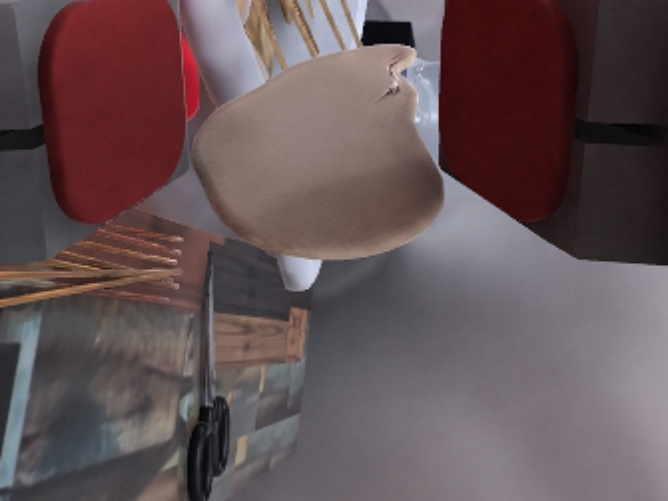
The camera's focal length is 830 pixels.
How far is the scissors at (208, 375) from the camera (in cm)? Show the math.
Physical size: about 16.1 cm
Edges: (208, 251), (208, 498)
Apparent size = 498 - 251 = 247 px
Distance from the camera = focal length * physical size / apparent size = 830 * 16.1 / 247 = 54.1 cm
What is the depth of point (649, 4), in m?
0.094
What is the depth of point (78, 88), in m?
0.108
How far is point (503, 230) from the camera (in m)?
0.878
